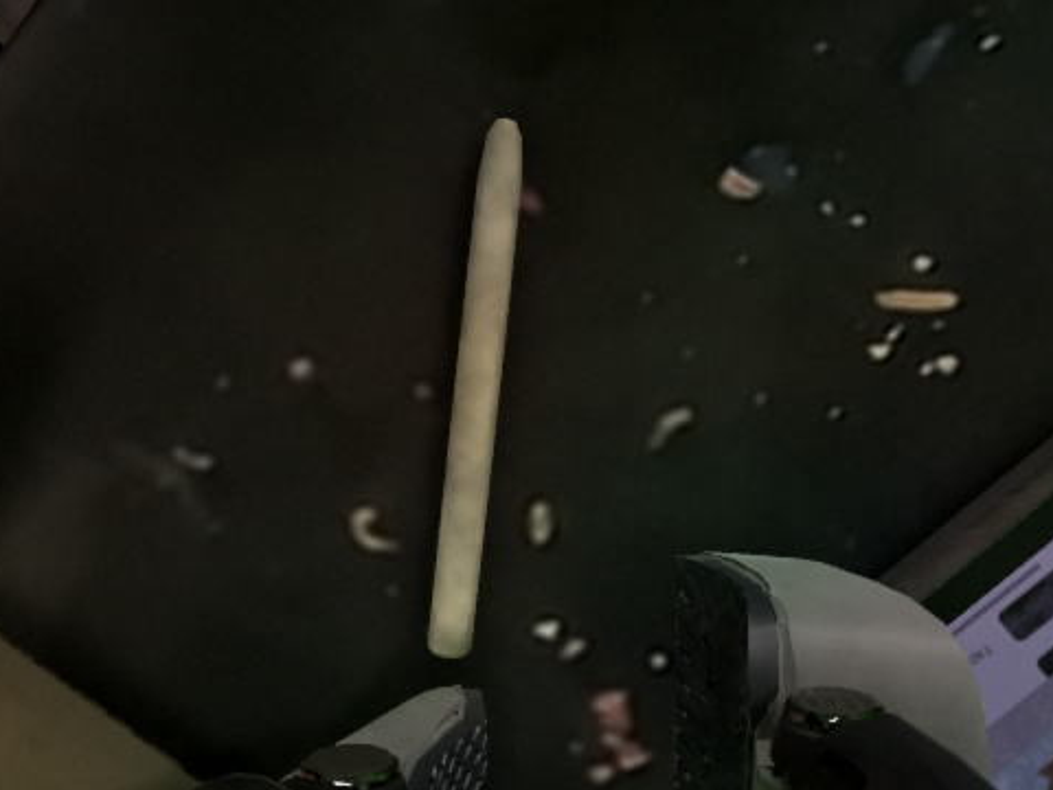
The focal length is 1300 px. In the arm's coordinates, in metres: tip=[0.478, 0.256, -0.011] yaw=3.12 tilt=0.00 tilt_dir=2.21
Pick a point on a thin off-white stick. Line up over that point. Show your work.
Thin off-white stick: at (474, 380)
Going straight down, the gripper lands at: (570, 667)
Offset right in the image ≈ -0.013 m
Offset up in the image ≈ 0.042 m
Image right, in the arm's axes = (cos(yaw), sin(yaw)) = (cos(3.12), sin(3.12)) = (-1.000, 0.022)
Image up, in the arm's axes = (-sin(yaw), cos(yaw)) = (-0.022, -1.000)
Move = offset right × image right + offset up × image up = -0.013 × (-1.000, 0.022) + 0.042 × (-0.022, -1.000) = (0.012, -0.042) m
Target = tip + move = (0.478, 0.256) + (0.012, -0.042) = (0.490, 0.214) m
Length of the move = √(0.012² + (-0.042)²) = 0.044 m
Already lined up (within 0.02 m)? 0.044 ≥ 0.02, so no
